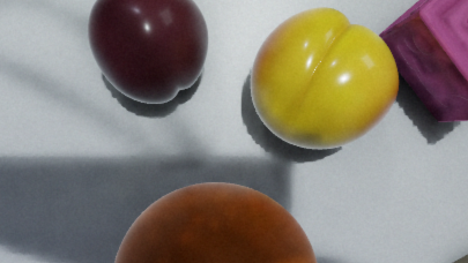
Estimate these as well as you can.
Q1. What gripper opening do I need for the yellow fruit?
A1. 2.3 in

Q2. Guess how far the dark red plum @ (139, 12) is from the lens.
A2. 6.8 in

